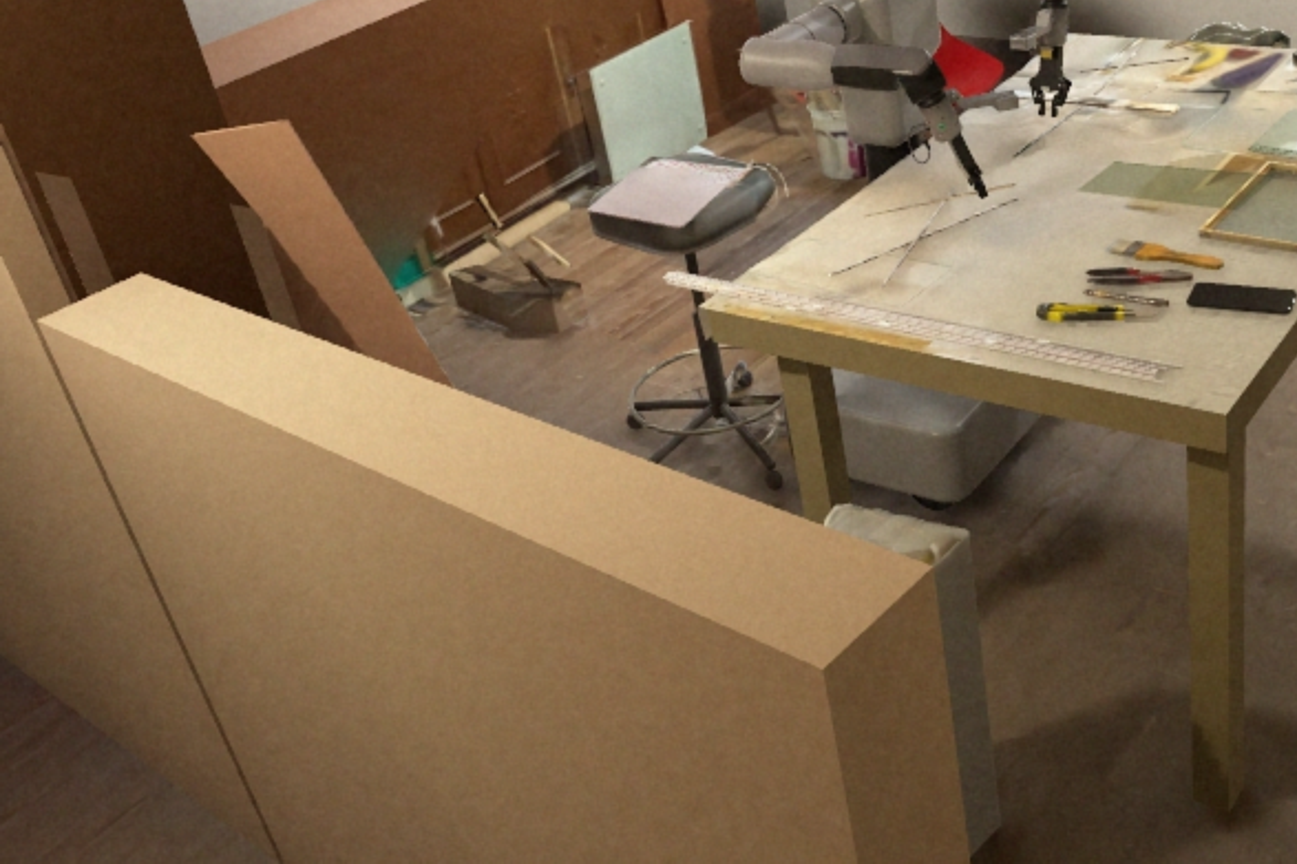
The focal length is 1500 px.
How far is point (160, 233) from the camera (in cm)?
242.8
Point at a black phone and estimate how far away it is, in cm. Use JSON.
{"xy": [1284, 306], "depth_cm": 243.3}
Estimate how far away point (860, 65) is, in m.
2.731
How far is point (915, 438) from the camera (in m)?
3.525
